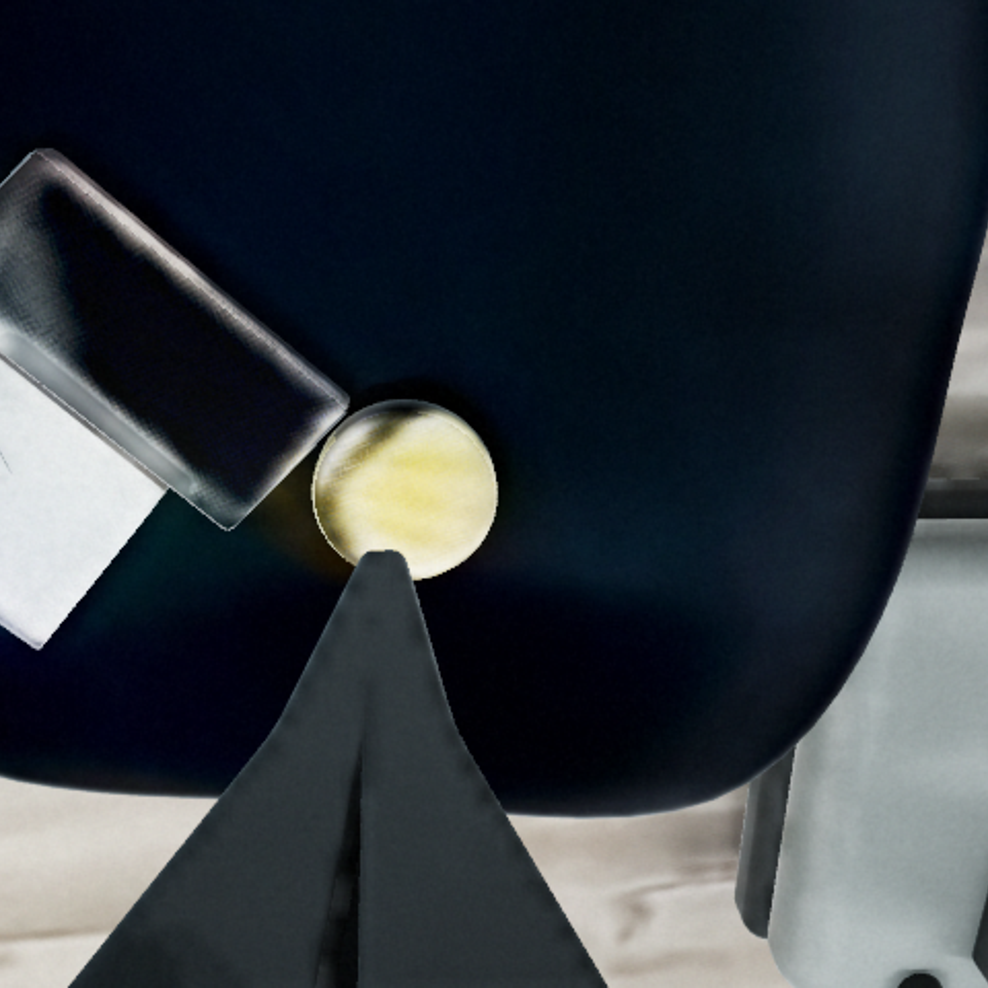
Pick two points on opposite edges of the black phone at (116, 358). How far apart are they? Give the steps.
Real size ~ 8.0 cm
Edges: (74, 410), (195, 266)
Size in pixels = sqrt((195 - 74)**2 + (410 - 266)**2) = 188 px
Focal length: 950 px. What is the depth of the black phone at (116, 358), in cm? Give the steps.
Distance = focal length * real size / size in pixels = 950 * 8.0 / 188 = 40.4 cm
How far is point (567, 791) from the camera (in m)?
0.492
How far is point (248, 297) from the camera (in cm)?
40.2
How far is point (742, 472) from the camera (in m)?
0.431
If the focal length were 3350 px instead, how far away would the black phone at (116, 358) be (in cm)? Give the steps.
Distance = focal length * real size / size in pixels = 3350 * 8.0 / 188 = 142.6 cm
